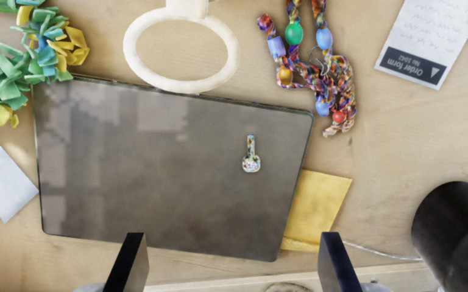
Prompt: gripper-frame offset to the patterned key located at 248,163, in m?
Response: right: 0.020; down: 0.113; forward: 0.294

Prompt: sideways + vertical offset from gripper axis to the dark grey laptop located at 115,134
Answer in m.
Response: left: 0.154; down: 0.071

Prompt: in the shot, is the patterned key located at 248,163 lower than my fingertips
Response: no

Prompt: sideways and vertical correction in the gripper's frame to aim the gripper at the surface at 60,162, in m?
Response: left: 0.233; down: 0.112

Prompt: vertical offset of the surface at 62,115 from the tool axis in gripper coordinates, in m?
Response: down: 0.045

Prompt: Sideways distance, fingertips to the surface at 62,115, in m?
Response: left: 0.217

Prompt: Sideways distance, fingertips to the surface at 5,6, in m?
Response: left: 0.252

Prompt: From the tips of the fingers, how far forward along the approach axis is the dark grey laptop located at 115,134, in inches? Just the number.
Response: 11.7

